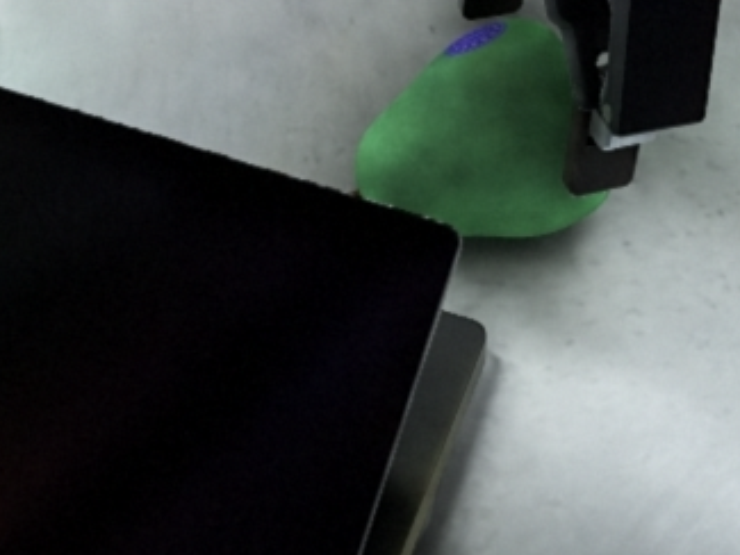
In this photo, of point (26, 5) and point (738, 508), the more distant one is point (26, 5).
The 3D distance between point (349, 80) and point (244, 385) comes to 177 millimeters.
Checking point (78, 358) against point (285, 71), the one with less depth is point (78, 358).
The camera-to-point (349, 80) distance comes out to 555 millimeters.
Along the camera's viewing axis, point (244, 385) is 406 millimeters out.
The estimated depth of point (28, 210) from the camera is 423 millimeters.
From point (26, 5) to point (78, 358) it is 205 millimeters.
